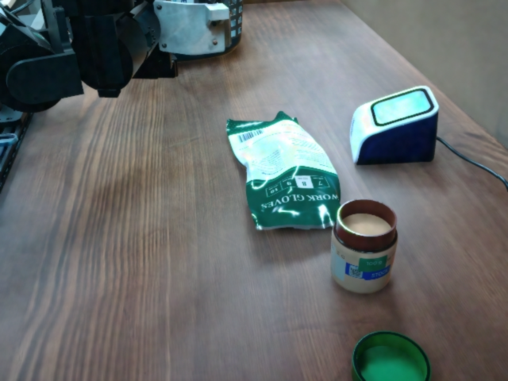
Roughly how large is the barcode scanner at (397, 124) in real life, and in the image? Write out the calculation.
Real size ≈ 12.4 cm
Edges: (351, 127), (437, 123)
Apparent size = √((437 - 351)² + (127 - 123)²) = 86 px
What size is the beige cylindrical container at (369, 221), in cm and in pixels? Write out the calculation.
Real size ≈ 10.0 cm
Edges: (361, 293), (366, 198)
Apparent size = √((366 - 361)² + (293 - 198)²) = 95 px
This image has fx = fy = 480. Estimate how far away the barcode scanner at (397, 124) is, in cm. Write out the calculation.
Distance from the camera = focal length × real size / apparent size = 480 × 12.4 / 86 = 69.2 cm
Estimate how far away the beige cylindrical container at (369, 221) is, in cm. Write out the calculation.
Distance from the camera = focal length × real size / apparent size = 480 × 10.0 / 95 = 50.5 cm
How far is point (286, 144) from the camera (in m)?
0.688
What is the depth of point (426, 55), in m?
0.921
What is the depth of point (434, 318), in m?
0.484
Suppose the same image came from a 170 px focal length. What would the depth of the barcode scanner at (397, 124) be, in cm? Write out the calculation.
Distance from the camera = focal length × real size / apparent size = 170 × 12.4 / 86 = 24.5 cm
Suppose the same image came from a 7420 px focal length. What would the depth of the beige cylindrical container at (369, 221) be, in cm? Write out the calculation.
Distance from the camera = focal length × real size / apparent size = 7420 × 10.0 / 95 = 781.1 cm
